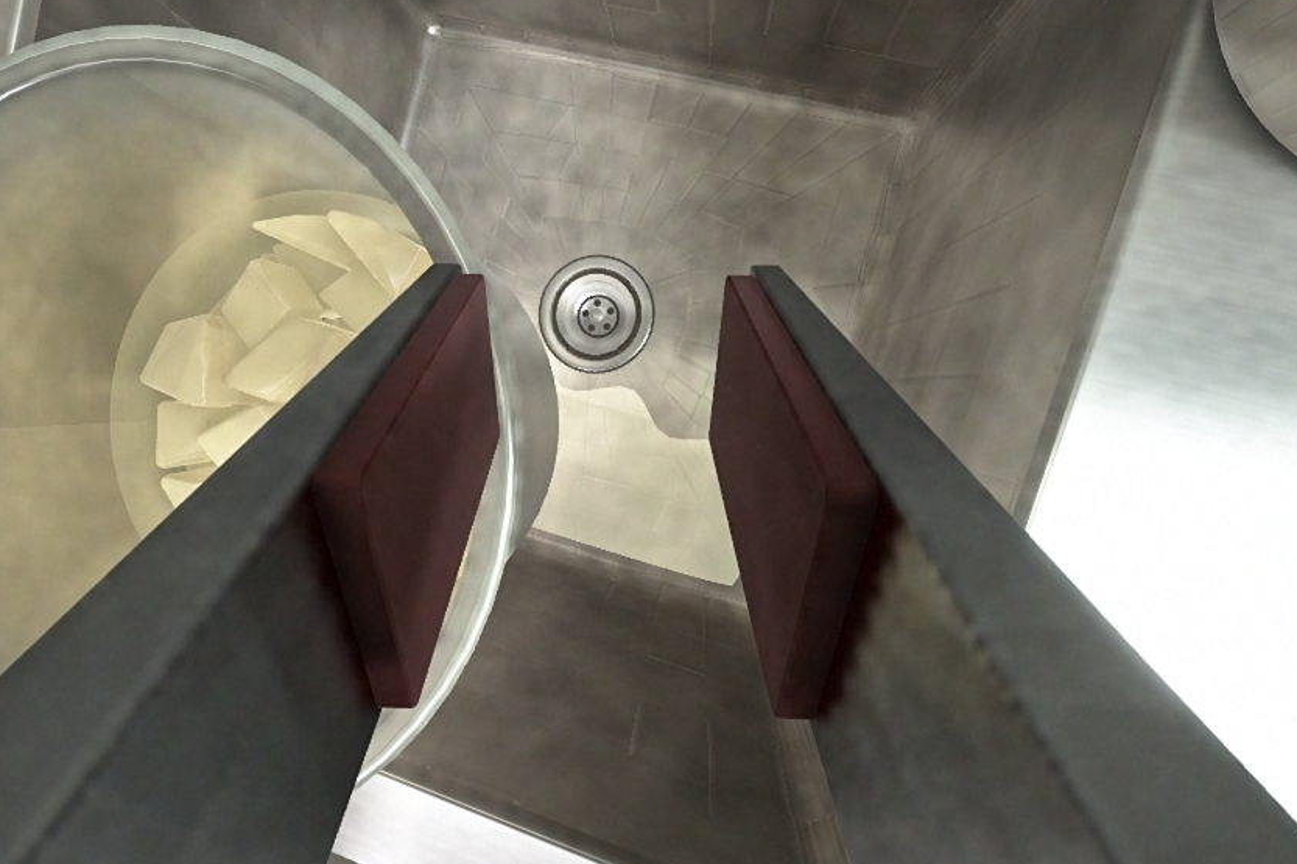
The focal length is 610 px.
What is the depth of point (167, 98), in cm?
14.2
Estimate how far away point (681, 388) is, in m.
0.606
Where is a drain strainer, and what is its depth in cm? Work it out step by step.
Pixel: (587, 321)
Edges: (596, 273), (596, 354)
Size in the image = 354 - 273 = 81 px
Actual size ≈ 8.1 cm
Distance = focal length × actual size / size in the image = 610 × 8.1 / 81 = 61.0 cm
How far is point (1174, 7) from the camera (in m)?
0.236
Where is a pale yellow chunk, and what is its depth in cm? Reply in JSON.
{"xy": [385, 263], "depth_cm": 18.7}
